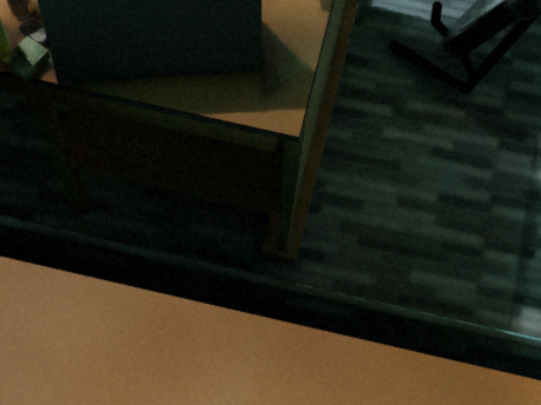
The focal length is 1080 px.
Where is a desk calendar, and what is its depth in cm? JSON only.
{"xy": [220, 21], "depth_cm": 129.2}
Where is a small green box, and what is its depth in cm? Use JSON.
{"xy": [21, 60], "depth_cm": 133.7}
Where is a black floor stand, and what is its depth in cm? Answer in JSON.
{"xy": [503, 48], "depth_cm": 196.1}
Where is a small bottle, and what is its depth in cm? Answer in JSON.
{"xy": [21, 2], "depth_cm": 135.0}
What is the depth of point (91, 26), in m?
1.27
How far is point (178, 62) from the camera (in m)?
1.34
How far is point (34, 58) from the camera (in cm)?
134.0
